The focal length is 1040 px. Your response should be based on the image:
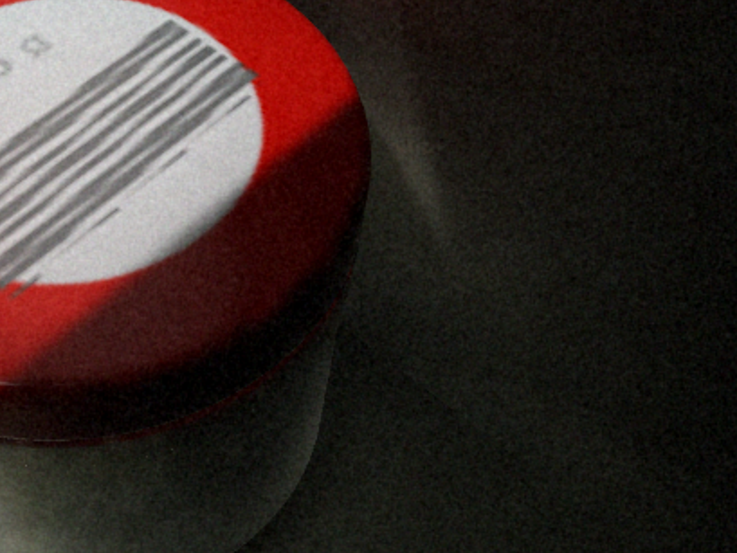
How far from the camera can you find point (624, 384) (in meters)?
0.196

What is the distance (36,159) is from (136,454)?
4.7cm

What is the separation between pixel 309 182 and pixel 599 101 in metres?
0.044

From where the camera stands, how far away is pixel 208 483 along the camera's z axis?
17.4 cm

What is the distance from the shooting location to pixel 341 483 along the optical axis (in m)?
0.229

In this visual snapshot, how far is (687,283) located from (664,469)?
0.166 feet

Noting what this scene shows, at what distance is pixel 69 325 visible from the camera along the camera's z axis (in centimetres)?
13.8

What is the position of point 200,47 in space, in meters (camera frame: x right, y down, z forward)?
(-0.028, -0.038, 0.171)

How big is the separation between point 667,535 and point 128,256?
132 millimetres

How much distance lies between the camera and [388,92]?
0.186 m

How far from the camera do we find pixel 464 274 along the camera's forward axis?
20.6 centimetres

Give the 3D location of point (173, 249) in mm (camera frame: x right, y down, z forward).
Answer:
(-28, -4, 148)

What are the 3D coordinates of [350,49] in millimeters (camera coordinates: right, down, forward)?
(-3, -40, 186)

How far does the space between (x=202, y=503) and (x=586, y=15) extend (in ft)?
0.333

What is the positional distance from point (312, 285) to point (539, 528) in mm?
106

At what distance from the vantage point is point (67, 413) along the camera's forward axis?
0.137 m

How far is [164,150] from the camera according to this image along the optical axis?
0.158 m

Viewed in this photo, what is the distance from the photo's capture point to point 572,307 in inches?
7.53
